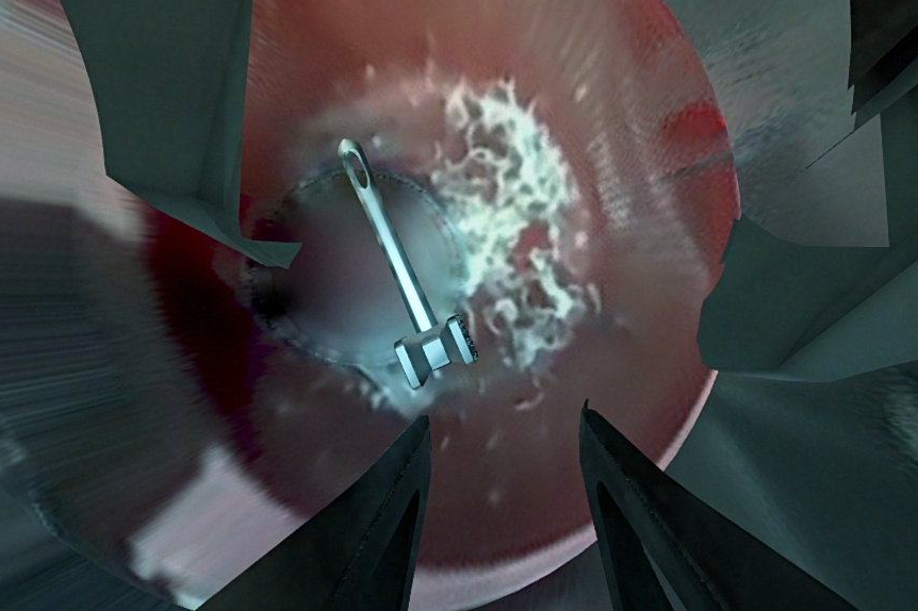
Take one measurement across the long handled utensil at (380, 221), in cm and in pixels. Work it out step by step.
Real span: about 18.5 cm
Opposite edges: (345, 139), (427, 328)
Span in the image = sqrt((427 - 345)^2 + (328 - 139)^2) = 206 px
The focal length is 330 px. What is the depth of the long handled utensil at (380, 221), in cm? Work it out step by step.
Depth = focal length * real span / span in the image = 330 * 18.5 / 206 = 29.6 cm
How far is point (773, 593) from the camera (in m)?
0.042
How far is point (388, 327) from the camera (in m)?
0.322
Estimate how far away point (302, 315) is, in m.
0.312
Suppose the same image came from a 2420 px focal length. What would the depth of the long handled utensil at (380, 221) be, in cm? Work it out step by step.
Depth = focal length * real span / span in the image = 2420 * 18.5 / 206 = 217.3 cm
